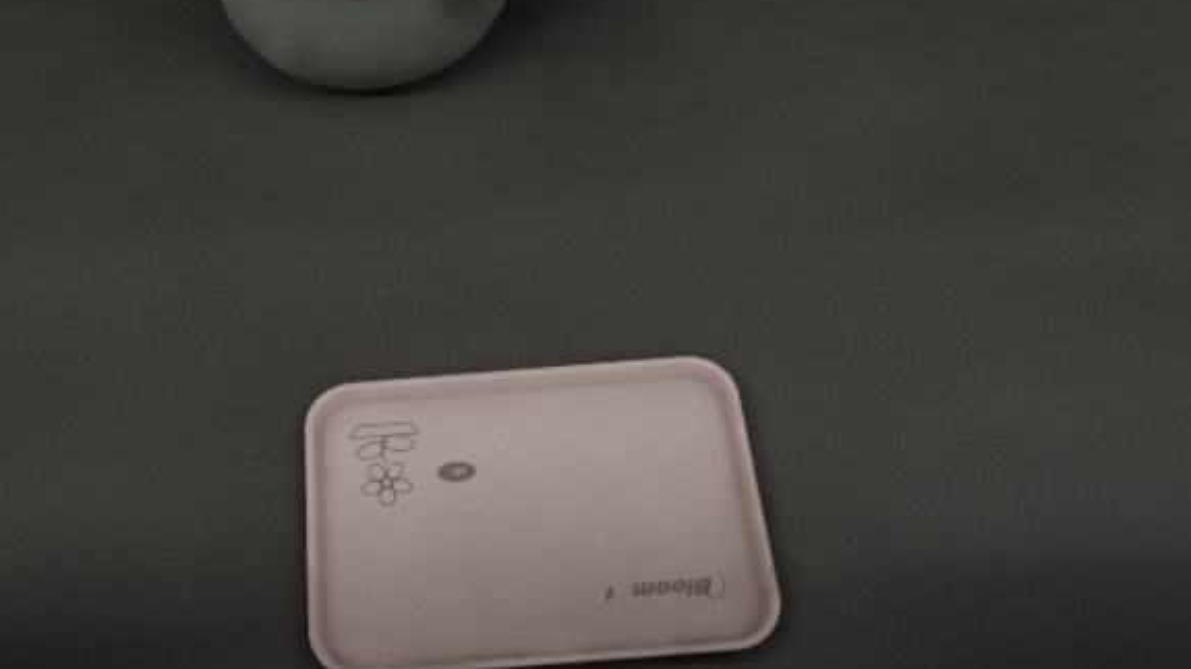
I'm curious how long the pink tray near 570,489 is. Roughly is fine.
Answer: ~0.3 meters
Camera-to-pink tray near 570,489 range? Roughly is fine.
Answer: ~1.2 meters
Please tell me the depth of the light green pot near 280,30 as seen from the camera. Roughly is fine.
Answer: ~1.3 meters
